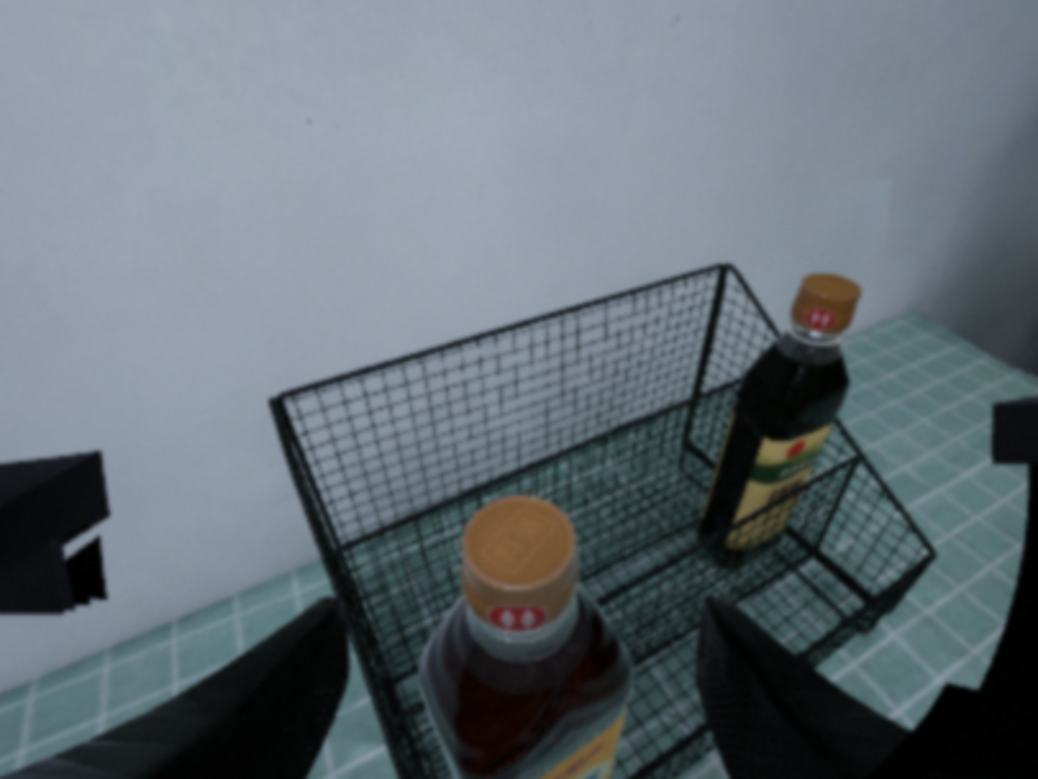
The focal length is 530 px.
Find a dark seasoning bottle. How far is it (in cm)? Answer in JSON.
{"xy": [793, 377], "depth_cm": 32.2}
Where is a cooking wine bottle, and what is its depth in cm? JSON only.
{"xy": [503, 723], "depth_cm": 16.5}
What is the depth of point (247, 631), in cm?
44.0
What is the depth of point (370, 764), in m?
0.366
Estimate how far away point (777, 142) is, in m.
0.498
